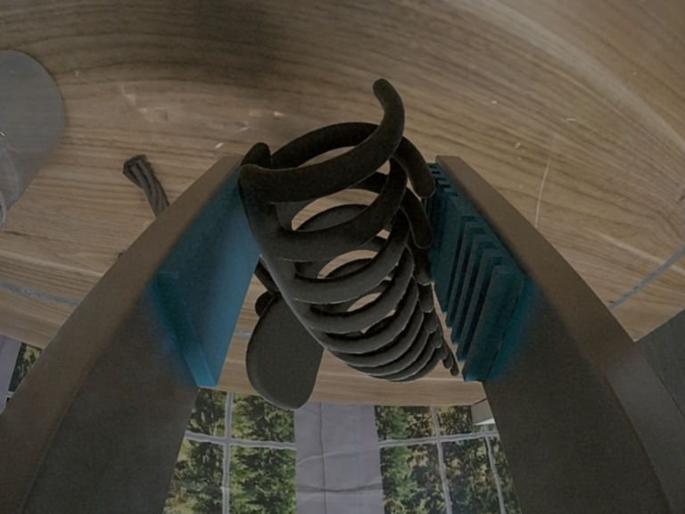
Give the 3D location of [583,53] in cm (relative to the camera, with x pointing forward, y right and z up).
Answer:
(12.8, 12.1, 10.2)

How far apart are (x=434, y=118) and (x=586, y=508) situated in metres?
0.176

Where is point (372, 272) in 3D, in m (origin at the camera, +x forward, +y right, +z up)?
(0.068, 0.006, -0.003)

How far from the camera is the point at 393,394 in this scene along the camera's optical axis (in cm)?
57.2

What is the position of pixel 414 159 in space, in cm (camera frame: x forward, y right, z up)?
(5.5, 1.2, 1.6)

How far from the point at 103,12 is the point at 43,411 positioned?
0.179 meters

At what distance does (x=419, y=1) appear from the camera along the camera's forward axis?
0.392ft

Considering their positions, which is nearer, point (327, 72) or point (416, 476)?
point (327, 72)

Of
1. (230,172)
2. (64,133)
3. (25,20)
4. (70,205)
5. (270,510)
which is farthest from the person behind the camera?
(270,510)

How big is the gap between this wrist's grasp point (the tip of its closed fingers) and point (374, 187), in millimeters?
10

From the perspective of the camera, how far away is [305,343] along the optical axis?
10.1 centimetres

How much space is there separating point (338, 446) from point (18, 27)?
67.5 cm

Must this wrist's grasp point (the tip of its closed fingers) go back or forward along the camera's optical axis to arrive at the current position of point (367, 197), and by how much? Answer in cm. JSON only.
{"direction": "forward", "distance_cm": 13.1}

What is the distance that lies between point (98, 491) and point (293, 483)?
0.606 m

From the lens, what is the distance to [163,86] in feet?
0.484

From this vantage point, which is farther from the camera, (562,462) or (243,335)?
(243,335)

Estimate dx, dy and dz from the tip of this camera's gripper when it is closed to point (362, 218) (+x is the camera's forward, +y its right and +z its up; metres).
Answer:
(-0.023, 0.004, -0.007)

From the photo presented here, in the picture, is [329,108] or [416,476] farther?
[416,476]

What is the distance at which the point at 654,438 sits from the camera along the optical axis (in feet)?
0.056

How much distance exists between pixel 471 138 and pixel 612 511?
0.187 meters

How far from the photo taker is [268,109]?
0.537 ft

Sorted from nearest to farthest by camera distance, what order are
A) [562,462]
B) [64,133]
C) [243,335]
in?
[562,462] → [64,133] → [243,335]

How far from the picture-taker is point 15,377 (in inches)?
17.37

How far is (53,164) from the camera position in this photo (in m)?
0.177

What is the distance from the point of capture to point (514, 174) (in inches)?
7.68

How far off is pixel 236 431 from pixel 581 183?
596mm

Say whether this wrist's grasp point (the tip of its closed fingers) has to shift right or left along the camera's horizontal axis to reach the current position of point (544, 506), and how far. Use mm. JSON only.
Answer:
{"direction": "right", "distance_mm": 22}
